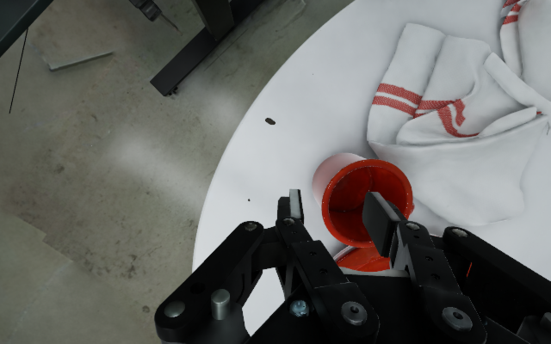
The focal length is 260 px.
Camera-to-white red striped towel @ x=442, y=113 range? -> 296 mm.
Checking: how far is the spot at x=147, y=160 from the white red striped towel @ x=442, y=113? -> 1011 mm.
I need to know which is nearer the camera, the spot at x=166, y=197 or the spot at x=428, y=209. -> The spot at x=428, y=209.
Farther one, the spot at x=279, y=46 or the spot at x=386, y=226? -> The spot at x=279, y=46.
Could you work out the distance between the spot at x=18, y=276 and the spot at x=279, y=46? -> 1425 mm.
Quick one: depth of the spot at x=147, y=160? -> 1035 mm.
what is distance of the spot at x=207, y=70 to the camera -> 975 mm.
